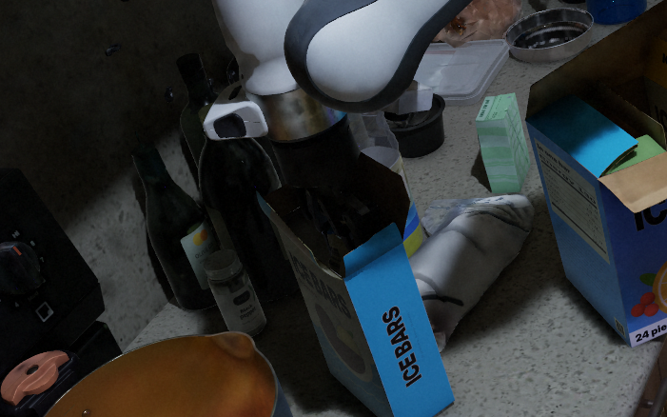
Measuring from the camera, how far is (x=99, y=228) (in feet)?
4.116

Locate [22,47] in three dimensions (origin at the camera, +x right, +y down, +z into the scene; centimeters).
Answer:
(-33.4, -17.3, 114.5)

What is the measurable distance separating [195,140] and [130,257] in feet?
0.537

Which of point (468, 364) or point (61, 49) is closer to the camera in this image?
point (468, 364)

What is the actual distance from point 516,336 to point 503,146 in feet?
0.945

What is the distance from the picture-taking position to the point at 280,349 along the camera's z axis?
1.216m

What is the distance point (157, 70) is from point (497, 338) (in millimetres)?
535

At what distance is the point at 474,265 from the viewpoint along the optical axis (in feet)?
3.917

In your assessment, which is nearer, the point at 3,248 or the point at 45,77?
the point at 3,248

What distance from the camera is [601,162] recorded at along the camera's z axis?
3.136 ft

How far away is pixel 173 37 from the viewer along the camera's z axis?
1340 millimetres

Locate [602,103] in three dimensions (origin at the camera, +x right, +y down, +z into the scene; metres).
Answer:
(0.269, -0.105, 1.052)

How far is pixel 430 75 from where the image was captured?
165.9cm

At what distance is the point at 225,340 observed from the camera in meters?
0.958

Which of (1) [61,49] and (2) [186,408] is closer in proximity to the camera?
(2) [186,408]

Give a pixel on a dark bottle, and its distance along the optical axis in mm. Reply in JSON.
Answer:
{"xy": [172, 239], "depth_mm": 1268}

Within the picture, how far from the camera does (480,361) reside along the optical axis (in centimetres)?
110.6

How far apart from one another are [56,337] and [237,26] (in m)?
0.367
